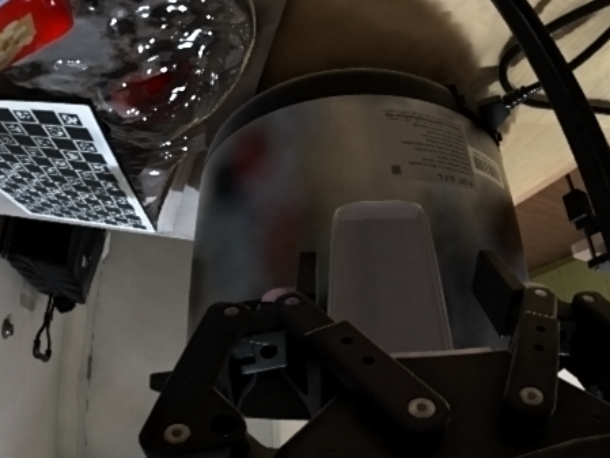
How far ahead of the fingertips, along the gripper's axis, is the clear plastic bag seen at (150, 30)? Roughly is fine.
-> 2 in
Self-check: in my camera frame, up or down to aim at the clear plastic bag seen at (150, 30)?
A. down B. up
-> B
how much to nudge the hand left or right for the clear plastic bag seen at (150, 30)
A. left 5 in B. right 5 in
-> A
Determine the lateral and vertical displacement of the end effector required to align it with point (30, 50) in the gripper's own frame.
A. right 8 in, down 5 in B. right 8 in, up 5 in C. left 8 in, down 5 in D. left 8 in, up 5 in
-> D
